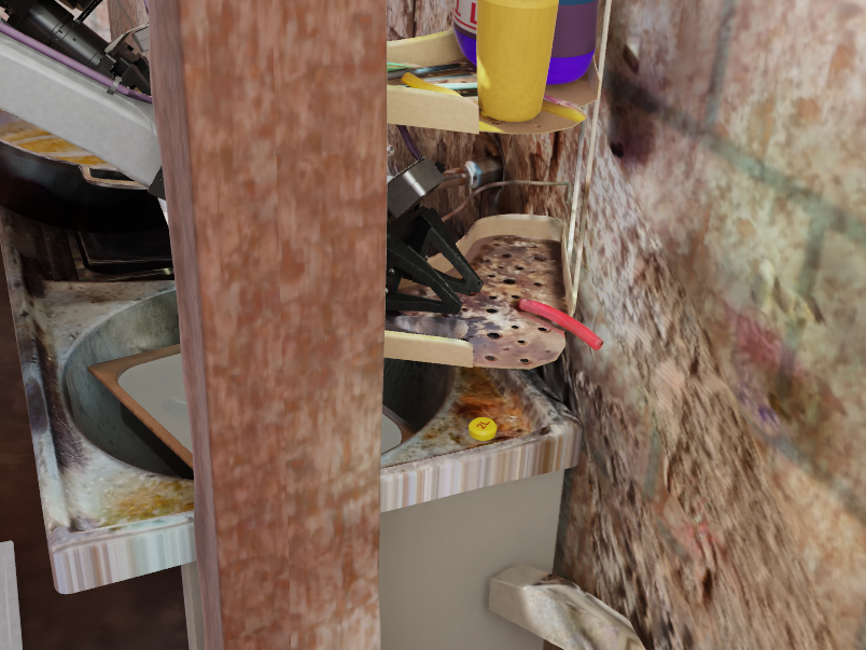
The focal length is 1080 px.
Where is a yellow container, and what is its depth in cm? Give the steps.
Pixel: (505, 37)
Edges: (476, 50), (551, 51)
Size in the image = sqrt((551 - 476)**2 + (51 - 50)**2) = 75 px
Actual size ~ 5.7 cm
Distance from the camera = focal length * actual size / size in the image = 1080 * 5.7 / 75 = 82.1 cm
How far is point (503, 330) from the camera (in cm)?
99.1
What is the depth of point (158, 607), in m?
1.967
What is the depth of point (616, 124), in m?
1.020
